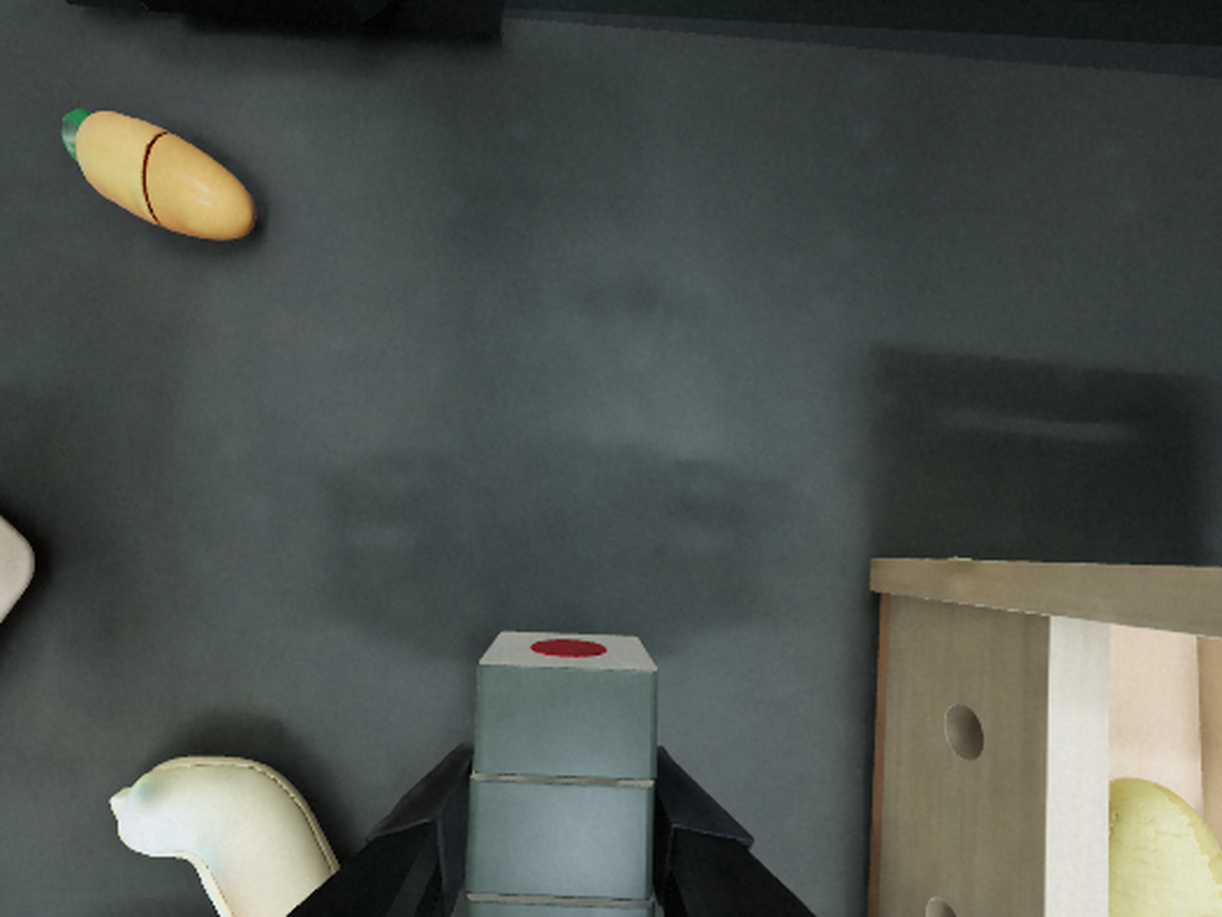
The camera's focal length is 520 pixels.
- length the rectangular block near (595, 820) please
- roughly 3.6 centimetres
- Please work out how wide the rectangular block near (595, 820) is.
- roughly 2.2 centimetres
- How far is the pale orange toy vegetable near (121, 167) from where the picture was taken?
- roughly 18.3 centimetres
- how far away is the banana from the camera in this shot
- roughly 16.0 centimetres
